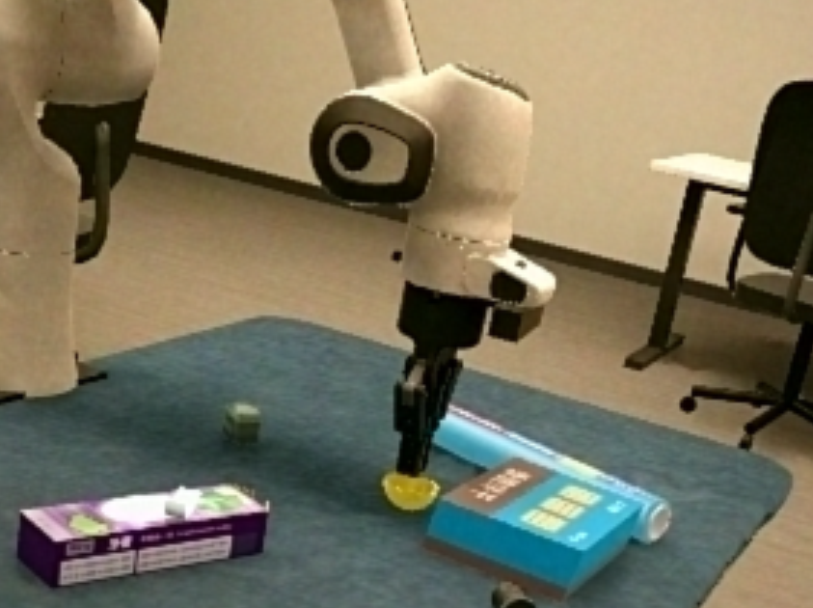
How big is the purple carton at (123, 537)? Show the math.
Real span ≈ 19.4 cm
Endpoints: (17, 551), (265, 520)
Span in pixels = sqrt((265 - 17)^2 + (551 - 520)^2) = 250 px
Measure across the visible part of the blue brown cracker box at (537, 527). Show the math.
Real span ≈ 16.3 cm
Endpoints: (445, 493), (613, 556)
Span in pixels = sqrt((613 - 445)^2 + (556 - 493)^2) = 179 px
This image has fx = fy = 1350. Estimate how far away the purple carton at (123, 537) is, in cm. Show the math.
Depth = focal length * real span / span in pixels = 1350 * 19.4 / 250 = 104.8 cm
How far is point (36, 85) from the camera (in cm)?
124.5
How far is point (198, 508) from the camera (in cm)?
105.5
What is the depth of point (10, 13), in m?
1.204
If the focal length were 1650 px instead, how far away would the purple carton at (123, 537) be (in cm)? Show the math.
Depth = focal length * real span / span in pixels = 1650 * 19.4 / 250 = 128.0 cm
